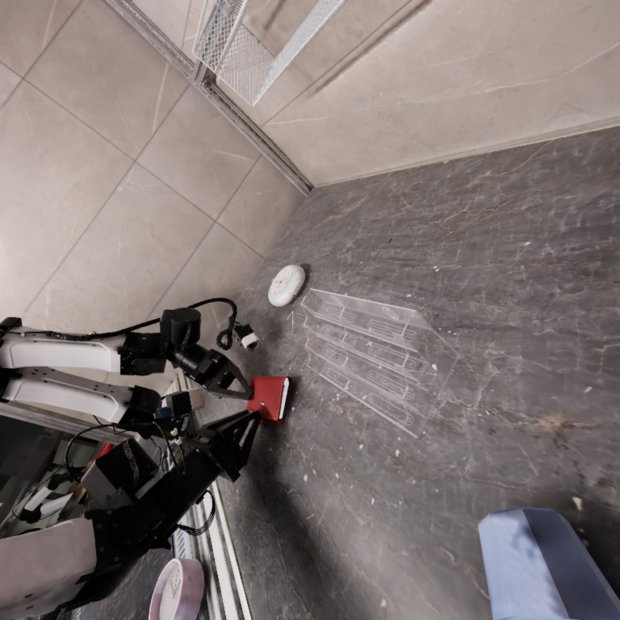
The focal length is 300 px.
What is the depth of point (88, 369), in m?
0.901
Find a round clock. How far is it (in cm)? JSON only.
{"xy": [185, 598], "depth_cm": 41.3}
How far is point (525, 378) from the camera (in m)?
0.285
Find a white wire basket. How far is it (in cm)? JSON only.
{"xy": [315, 17], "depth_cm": 41.4}
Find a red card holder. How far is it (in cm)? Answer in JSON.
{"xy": [271, 411], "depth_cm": 51.1}
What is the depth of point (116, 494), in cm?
37.5
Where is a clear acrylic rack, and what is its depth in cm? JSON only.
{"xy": [355, 366], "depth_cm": 39.8}
